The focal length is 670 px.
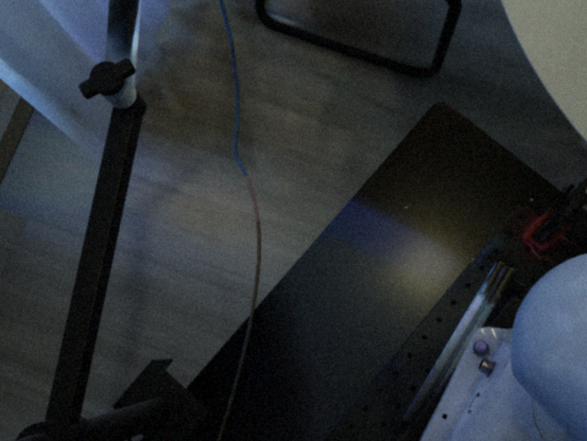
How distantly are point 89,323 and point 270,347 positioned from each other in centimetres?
31.2

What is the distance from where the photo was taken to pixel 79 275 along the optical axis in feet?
1.653

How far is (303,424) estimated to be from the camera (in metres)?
0.758

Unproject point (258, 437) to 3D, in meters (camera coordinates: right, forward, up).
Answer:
(-0.039, 0.759, -0.242)

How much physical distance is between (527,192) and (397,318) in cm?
21.2

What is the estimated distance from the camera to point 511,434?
23.30 inches

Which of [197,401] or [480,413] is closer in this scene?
[480,413]

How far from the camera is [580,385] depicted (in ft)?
1.107

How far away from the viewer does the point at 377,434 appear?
73.7 cm

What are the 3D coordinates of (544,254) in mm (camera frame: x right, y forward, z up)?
(284, 756, -38)

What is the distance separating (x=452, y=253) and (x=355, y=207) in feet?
0.404

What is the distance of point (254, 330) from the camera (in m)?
0.780

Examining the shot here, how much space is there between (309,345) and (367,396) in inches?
3.33

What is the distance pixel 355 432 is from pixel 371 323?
119 mm

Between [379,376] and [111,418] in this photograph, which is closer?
[111,418]

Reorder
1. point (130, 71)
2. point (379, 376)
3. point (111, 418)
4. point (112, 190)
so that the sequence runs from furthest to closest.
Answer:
point (379, 376)
point (111, 418)
point (112, 190)
point (130, 71)

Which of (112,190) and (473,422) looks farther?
(473,422)

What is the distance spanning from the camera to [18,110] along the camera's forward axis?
165.9 cm

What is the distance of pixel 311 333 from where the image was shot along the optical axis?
2.540 ft

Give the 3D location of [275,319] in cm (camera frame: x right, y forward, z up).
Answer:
(-2.1, 78.0, -11.4)

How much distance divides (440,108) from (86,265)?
1.579 feet

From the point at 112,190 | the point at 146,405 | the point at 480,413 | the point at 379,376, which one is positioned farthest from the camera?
the point at 379,376

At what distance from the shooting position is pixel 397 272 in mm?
778
